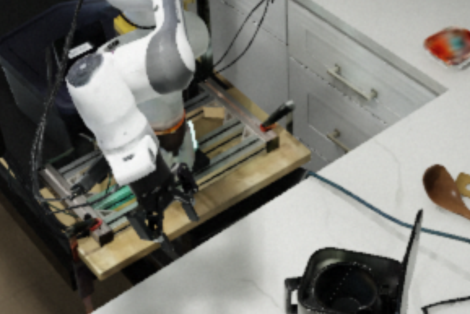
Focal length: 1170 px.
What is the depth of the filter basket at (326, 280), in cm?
200.8
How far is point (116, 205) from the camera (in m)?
2.73
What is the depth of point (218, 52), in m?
3.42
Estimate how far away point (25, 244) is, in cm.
370.1
